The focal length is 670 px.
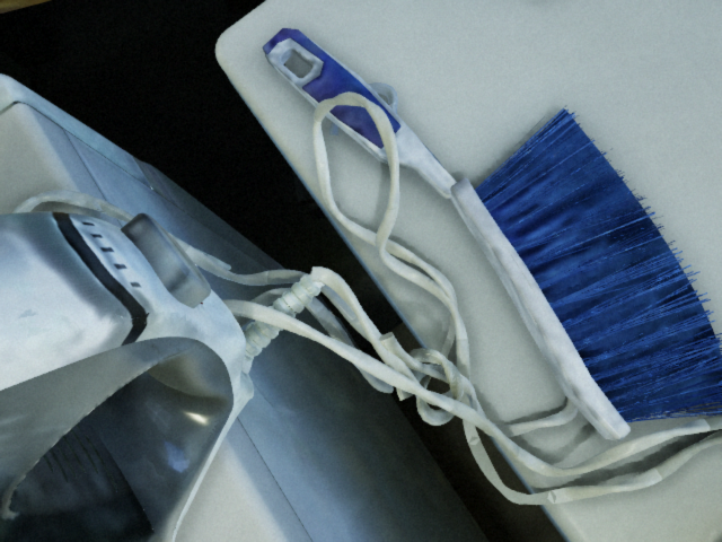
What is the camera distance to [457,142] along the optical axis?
1.273ft

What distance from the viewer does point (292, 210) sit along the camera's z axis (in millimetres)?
1397

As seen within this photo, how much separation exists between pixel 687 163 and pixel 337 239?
103.0cm

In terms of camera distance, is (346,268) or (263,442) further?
(346,268)

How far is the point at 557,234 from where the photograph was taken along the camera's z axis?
0.352m

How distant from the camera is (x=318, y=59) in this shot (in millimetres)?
391

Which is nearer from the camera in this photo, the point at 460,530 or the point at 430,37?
the point at 430,37

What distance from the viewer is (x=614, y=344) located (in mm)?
338

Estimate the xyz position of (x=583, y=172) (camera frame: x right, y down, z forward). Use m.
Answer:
(0.118, -0.052, 0.356)

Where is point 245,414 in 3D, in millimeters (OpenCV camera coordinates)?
(-60, 75, 349)

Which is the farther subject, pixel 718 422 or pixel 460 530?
pixel 460 530

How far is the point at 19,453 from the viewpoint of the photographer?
0.484 feet

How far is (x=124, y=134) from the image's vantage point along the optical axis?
4.849 feet

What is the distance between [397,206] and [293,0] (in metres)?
0.175

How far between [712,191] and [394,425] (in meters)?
0.700

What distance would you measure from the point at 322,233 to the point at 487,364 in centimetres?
103.5

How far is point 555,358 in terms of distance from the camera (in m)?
0.331
